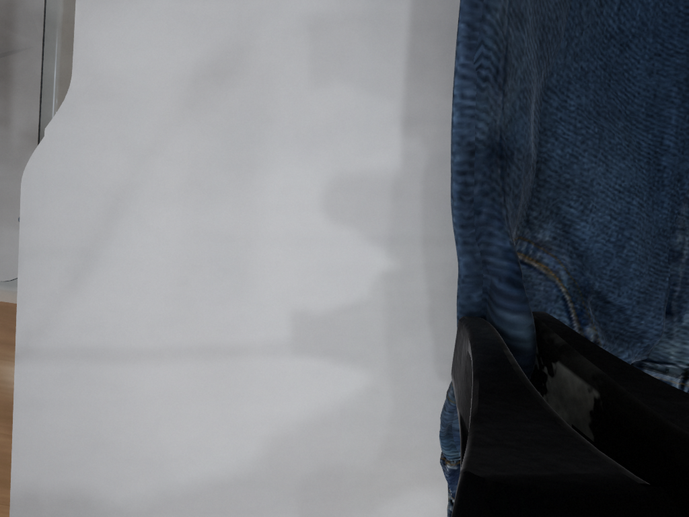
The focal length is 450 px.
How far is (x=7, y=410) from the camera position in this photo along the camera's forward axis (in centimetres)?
103.3

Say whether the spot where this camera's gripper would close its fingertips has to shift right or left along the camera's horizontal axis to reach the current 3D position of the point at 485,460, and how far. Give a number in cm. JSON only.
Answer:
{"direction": "left", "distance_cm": 2.4}

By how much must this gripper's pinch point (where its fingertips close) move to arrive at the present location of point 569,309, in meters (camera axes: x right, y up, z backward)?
(0.050, 0.002, -0.062)

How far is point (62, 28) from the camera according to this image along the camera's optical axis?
20.64 inches

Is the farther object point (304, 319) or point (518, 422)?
point (304, 319)

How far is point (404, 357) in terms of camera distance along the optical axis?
0.249m

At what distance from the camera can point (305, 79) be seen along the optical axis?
0.225 m

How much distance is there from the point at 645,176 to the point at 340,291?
150 millimetres

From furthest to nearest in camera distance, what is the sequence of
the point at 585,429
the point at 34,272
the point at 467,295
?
the point at 34,272 → the point at 467,295 → the point at 585,429

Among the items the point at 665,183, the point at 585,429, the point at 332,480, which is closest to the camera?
the point at 585,429

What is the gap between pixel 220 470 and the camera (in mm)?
259

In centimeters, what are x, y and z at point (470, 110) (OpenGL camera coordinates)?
(3.1, 3.6, -11.1)

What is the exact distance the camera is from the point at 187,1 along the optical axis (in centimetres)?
21.8

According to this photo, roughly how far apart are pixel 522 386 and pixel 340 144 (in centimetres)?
17.1

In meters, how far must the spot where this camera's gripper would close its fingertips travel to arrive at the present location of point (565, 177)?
0.084

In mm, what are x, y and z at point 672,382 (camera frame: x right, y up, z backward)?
(155, -59, -214)

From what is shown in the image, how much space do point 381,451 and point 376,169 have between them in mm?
157

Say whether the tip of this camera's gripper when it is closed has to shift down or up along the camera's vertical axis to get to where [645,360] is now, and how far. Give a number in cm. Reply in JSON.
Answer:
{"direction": "down", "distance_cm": 2.5}

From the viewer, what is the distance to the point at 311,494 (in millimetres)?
262

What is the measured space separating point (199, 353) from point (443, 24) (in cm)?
21.1

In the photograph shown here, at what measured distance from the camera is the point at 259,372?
249 millimetres

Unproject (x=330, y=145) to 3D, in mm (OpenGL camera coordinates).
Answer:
(-7, 58, -230)

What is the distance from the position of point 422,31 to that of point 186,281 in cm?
17.5

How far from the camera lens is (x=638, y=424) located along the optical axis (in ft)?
0.250

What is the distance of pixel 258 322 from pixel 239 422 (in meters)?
0.059

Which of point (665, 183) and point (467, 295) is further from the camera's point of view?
point (665, 183)

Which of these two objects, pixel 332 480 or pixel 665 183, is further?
pixel 332 480
